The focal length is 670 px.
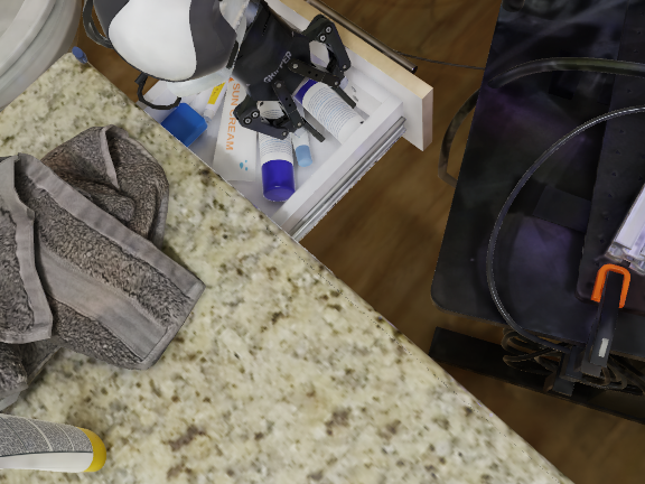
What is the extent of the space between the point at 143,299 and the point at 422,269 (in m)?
0.934

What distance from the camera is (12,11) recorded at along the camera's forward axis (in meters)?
1.515

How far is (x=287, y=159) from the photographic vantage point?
2.456 feet

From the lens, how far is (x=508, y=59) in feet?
2.557

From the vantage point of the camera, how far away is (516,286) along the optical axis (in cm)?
68.5

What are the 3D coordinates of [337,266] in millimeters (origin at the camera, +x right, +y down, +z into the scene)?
(33, 53, 1480)

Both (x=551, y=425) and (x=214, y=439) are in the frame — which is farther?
(x=551, y=425)

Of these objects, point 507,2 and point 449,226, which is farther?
point 507,2

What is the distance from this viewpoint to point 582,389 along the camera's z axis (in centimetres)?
126.1

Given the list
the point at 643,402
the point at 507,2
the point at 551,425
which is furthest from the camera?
the point at 551,425

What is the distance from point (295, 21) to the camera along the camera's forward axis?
0.779 meters

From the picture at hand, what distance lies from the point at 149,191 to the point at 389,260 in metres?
0.901

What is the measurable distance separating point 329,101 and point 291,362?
32.3 centimetres

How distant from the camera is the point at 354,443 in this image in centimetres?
54.3

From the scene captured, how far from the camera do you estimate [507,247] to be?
70.1cm

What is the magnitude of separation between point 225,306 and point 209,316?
0.017 metres

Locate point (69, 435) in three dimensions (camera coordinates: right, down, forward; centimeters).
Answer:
(-20.0, 15.3, 52.4)

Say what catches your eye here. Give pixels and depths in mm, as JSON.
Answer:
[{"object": "thin curved cord", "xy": [503, 213], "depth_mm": 680}, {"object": "grey towel", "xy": [38, 241], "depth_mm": 567}]
